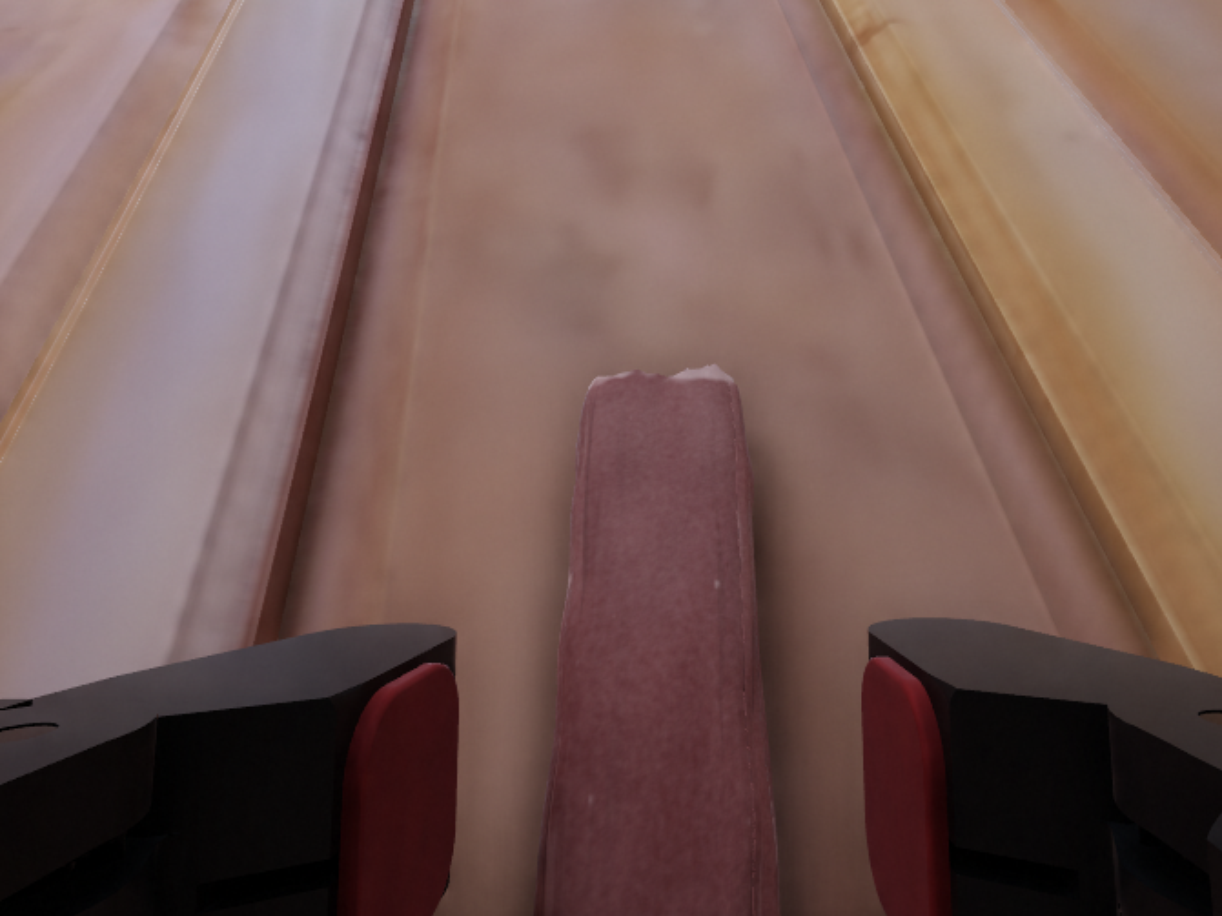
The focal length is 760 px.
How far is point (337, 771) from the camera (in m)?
0.09
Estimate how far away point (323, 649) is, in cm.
11.2
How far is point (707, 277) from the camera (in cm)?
23.2
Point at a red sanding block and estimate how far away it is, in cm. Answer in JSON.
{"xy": [641, 798], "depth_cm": 12.3}
